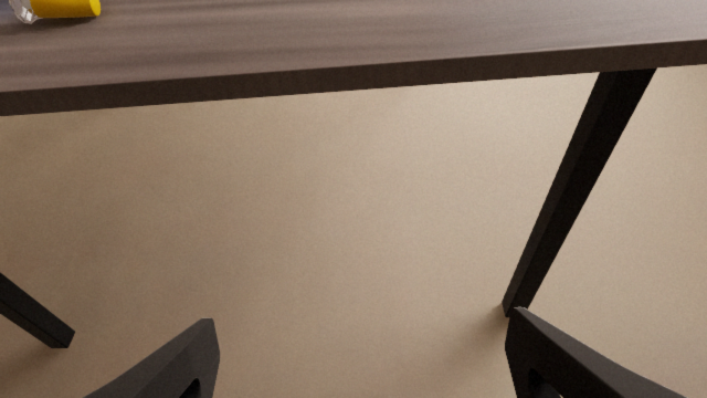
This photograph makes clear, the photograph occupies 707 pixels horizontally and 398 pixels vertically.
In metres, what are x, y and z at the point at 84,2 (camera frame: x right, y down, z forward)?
(-0.194, -0.141, 0.313)

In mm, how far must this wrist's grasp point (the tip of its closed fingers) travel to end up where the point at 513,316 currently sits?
39

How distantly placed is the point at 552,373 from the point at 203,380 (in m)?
0.079

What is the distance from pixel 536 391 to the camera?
0.321 feet

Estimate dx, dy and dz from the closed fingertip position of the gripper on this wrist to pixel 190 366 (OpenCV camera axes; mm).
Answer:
(-38, 2, -17)

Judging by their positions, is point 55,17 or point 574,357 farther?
point 55,17

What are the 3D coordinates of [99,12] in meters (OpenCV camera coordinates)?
(-0.191, -0.140, 0.327)

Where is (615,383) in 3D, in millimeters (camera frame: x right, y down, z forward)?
(43, 30, 71)

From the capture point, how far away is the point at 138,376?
8.0 centimetres

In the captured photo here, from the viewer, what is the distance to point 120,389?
76 millimetres

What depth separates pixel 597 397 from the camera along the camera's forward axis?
7.3cm

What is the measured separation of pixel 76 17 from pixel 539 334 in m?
0.374

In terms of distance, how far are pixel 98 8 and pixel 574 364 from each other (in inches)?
14.95

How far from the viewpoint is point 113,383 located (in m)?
0.078

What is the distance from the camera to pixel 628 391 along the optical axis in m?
0.068

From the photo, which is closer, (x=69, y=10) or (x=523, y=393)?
(x=523, y=393)

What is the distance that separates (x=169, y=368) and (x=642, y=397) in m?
0.083

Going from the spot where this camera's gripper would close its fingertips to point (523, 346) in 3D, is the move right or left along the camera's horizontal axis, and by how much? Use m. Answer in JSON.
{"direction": "right", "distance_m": 0.038}

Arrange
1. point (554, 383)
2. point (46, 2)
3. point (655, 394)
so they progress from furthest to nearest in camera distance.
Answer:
1. point (46, 2)
2. point (554, 383)
3. point (655, 394)

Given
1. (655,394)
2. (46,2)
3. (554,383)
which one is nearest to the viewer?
(655,394)

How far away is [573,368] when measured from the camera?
0.080 m

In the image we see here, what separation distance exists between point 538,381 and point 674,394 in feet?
0.114

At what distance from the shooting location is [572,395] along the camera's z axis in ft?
0.264

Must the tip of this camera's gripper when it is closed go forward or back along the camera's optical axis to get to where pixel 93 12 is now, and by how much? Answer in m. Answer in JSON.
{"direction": "forward", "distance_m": 0.205}

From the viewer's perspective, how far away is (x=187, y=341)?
0.096 meters

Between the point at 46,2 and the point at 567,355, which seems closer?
the point at 567,355
